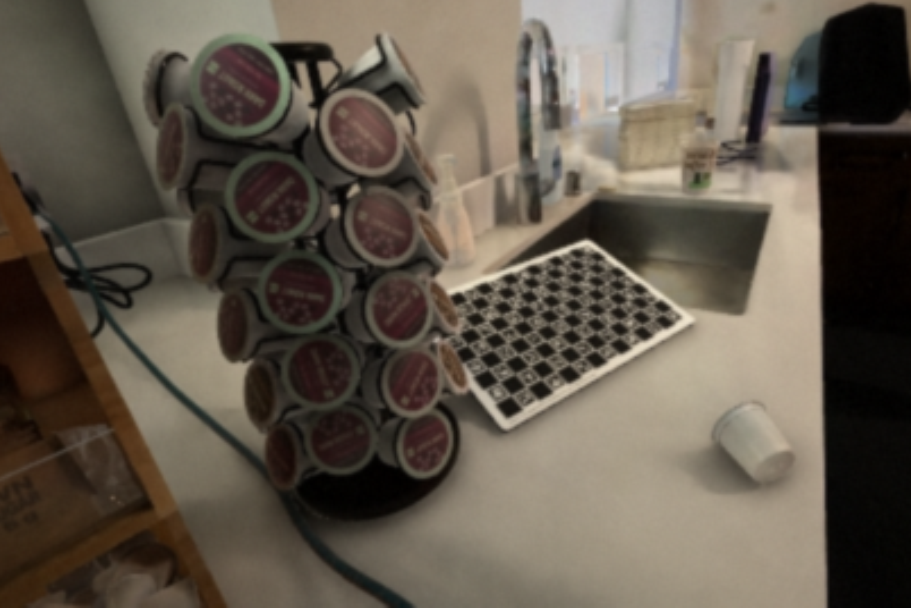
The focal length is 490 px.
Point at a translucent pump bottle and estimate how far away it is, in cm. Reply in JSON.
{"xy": [463, 243], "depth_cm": 82.1}
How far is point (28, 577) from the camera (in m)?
0.201
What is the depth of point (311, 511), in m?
0.391
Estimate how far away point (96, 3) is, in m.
0.734
